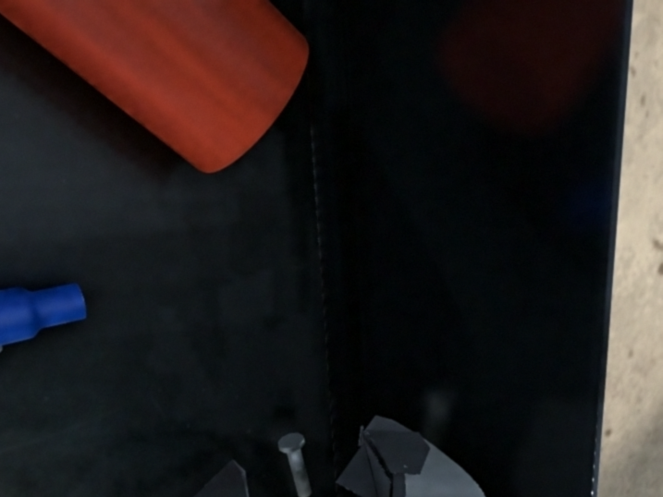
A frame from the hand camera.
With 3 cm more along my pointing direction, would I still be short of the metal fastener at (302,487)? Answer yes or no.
no

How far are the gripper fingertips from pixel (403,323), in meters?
Around 0.052 m, I'd say.

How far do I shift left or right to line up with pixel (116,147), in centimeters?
4.0 cm left or so.

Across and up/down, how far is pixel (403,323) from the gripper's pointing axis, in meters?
In the gripper's own frame, pointing the fingers straight at pixel (403,323) calls for a shift of 0.028 m right and 0.041 m up.

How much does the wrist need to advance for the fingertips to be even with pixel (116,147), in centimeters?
About 1.1 cm along the axis.

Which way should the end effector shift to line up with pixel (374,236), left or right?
Right, that's it.

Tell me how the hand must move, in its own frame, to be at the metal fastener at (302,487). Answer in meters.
Move 0.002 m right, 0.011 m down and 0.020 m forward.

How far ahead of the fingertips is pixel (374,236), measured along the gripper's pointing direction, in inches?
Estimated 1.0 in.

